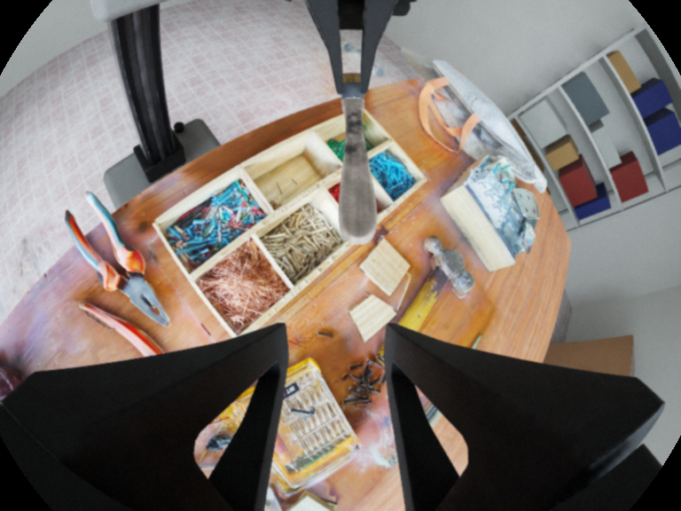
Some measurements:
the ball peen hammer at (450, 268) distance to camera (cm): 35.3
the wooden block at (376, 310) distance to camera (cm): 32.0
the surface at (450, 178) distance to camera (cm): 45.5
